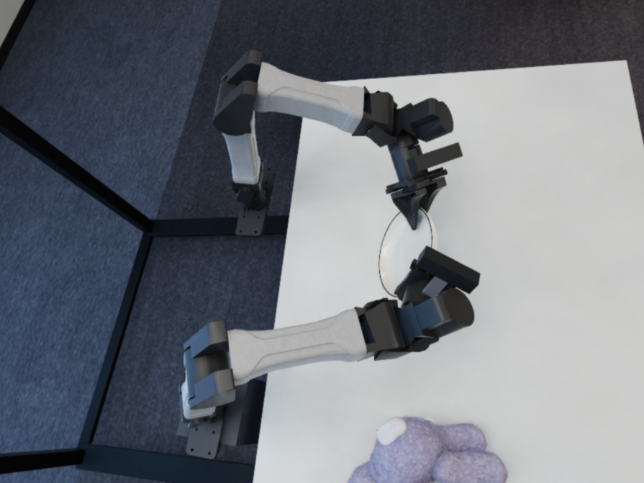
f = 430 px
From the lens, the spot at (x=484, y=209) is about 0.996 m away.
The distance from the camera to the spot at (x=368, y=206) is 1.057 m.
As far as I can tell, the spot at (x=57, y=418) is 1.827 m from the camera.
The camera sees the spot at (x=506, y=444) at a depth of 0.815 m.
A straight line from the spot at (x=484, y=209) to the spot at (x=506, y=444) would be 0.486 m long.
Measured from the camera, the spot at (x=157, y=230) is 1.968 m away.
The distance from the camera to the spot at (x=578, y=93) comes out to 1.061 m.
